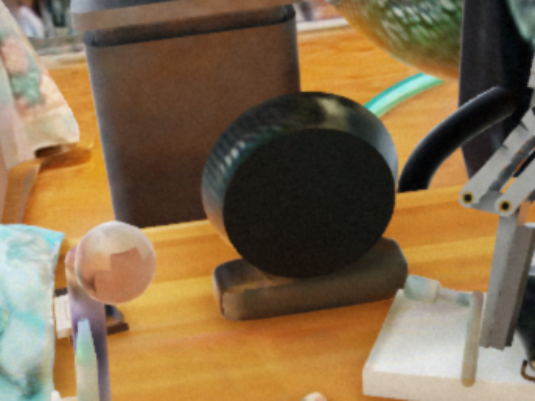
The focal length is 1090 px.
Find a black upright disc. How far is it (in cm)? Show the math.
Pixel: (302, 193)
Opposite edges: (207, 214), (396, 192)
Apparent size = sqrt((396 - 207)**2 + (214 - 192)**2) = 190 px
True size ~ 10.5 cm
Depth = focal length * true size / apparent size = 1090 * 10.5 / 190 = 60.2 cm
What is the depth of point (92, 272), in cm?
33.0
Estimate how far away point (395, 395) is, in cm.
56.4
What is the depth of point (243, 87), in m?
0.821
